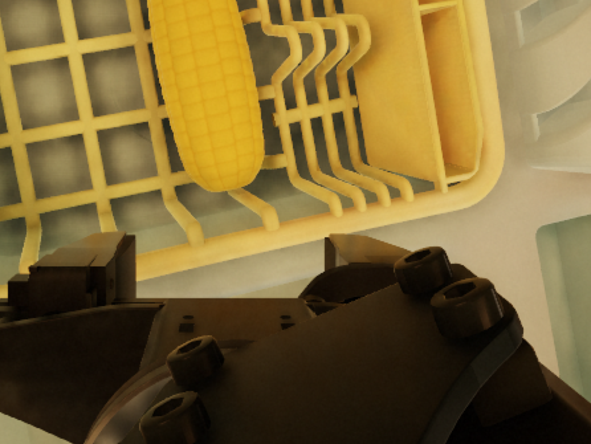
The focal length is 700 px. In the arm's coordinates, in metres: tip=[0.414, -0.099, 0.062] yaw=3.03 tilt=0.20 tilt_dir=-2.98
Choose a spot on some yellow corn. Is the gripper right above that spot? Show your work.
Yellow corn: pixel (188, 28)
Where the gripper would land: (212, 256)
Gap right in the image ≈ -0.005 m
Gap up in the image ≈ 0.072 m
Image right, in the arm's axes = (cos(yaw), sin(yaw)) = (cos(3.03), sin(3.03)) = (-0.994, 0.111)
Image up, in the arm's axes = (-sin(yaw), cos(yaw)) = (-0.111, -0.994)
Move = gap right * image right + gap up * image up = -0.005 * (-0.994, 0.111) + 0.072 * (-0.111, -0.994) = (-0.003, -0.072) m
Goal = tip + move = (0.414, -0.099) + (-0.003, -0.072) = (0.411, -0.171) m
Length of the move = sqrt((-0.003)^2 + (-0.072)^2) = 0.072 m
Lined up (within 0.02 m)? 0.072 >= 0.02, so no
